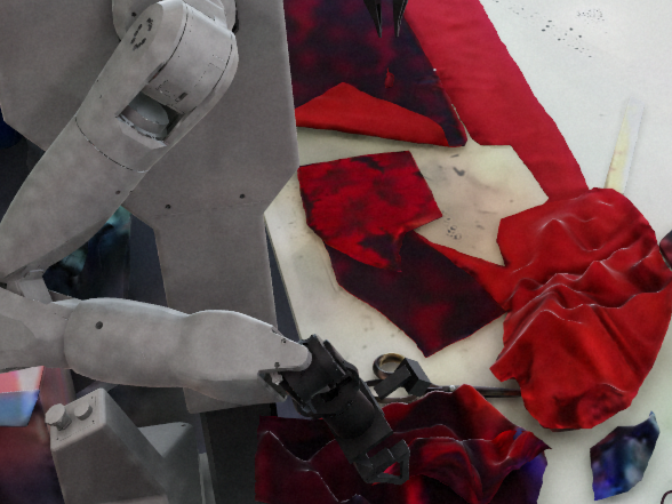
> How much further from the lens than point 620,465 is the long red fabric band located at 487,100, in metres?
0.67
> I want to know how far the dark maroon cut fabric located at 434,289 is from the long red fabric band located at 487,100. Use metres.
0.49
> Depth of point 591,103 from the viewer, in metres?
2.91
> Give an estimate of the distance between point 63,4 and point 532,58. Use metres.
1.13
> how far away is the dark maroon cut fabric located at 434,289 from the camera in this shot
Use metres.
2.58
